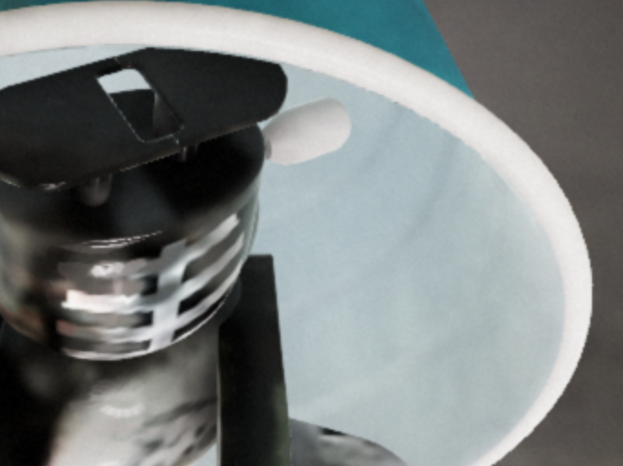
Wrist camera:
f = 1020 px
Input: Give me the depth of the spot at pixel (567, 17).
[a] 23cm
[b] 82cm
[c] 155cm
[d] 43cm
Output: [a]
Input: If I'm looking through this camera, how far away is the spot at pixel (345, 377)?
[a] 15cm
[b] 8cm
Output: [a]
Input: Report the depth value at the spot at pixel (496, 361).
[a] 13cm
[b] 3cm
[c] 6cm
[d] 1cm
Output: [a]
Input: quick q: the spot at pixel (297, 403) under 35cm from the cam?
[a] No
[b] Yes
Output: [b]
